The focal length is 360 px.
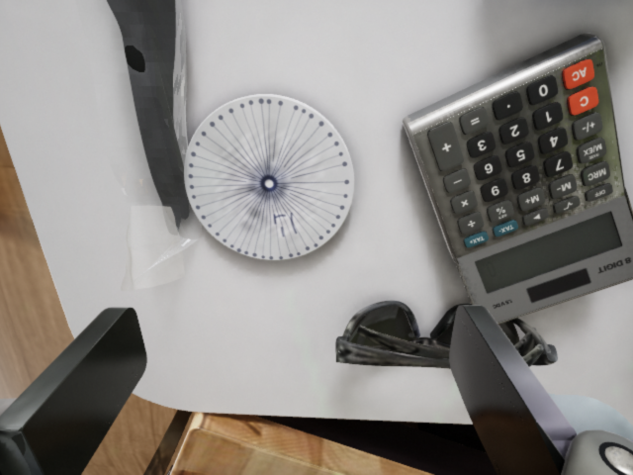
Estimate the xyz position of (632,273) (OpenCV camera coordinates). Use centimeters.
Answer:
(18.9, 2.2, 21.0)

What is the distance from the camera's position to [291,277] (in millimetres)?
250

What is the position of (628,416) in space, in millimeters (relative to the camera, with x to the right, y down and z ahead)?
(269, 154, 302)

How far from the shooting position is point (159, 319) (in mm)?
269

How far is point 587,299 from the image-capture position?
0.253m

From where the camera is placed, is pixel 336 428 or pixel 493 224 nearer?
pixel 493 224

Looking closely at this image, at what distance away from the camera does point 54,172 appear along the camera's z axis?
0.222 m

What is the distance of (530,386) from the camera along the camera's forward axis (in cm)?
6.6

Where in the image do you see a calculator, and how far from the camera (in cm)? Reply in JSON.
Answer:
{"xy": [494, 167], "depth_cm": 19.8}

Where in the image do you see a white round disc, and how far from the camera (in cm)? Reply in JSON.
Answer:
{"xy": [239, 183], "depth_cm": 21.3}

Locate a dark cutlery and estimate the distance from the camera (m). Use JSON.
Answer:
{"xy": [154, 104], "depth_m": 0.184}

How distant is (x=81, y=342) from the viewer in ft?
0.260

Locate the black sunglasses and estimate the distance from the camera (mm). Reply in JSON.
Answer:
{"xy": [381, 342], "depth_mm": 212}

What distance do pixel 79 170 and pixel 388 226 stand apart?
0.196 m

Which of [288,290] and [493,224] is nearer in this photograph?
[493,224]

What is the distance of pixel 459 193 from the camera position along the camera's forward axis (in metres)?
0.206

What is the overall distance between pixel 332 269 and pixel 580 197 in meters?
0.155

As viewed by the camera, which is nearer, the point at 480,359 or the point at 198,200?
the point at 480,359

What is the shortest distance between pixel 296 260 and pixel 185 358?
0.128 metres

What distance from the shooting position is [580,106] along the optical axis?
184 millimetres

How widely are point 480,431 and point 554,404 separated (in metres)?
0.023
